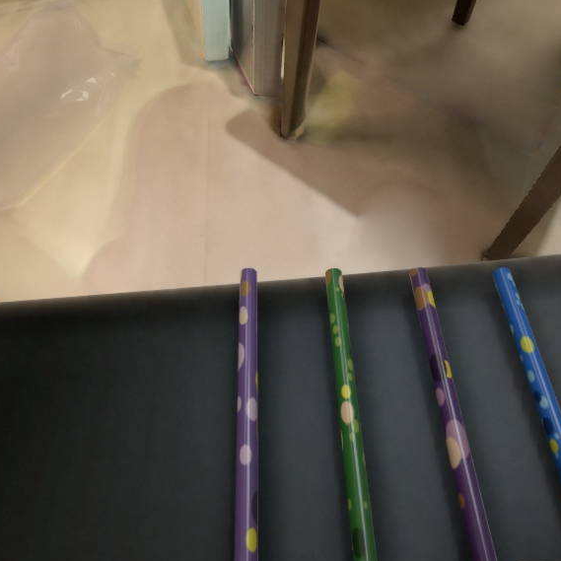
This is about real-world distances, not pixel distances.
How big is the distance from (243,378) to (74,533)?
7.1 centimetres

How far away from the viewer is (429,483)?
6.83 inches

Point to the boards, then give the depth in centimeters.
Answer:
(207,21), 83.8 centimeters

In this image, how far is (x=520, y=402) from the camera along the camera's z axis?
0.629 feet

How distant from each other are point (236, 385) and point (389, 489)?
2.51 inches

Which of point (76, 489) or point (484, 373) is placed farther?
point (484, 373)

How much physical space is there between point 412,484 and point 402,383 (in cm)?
3.7

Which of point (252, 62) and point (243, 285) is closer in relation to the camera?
point (243, 285)

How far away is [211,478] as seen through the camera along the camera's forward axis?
6.76 inches

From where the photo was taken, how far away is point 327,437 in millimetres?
182

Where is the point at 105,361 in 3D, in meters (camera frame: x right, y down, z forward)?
(-0.067, 0.031, 0.196)

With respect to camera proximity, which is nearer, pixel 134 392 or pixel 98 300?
pixel 134 392

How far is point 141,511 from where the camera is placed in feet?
0.541

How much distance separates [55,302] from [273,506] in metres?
0.129

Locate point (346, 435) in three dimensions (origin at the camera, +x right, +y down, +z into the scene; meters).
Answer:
(0.022, 0.051, 0.171)

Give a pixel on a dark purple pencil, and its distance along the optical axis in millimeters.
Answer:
(461, 472), 165 millimeters

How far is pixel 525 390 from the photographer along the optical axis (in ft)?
0.638

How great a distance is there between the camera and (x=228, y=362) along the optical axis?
198mm

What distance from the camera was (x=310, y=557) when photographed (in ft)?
0.523
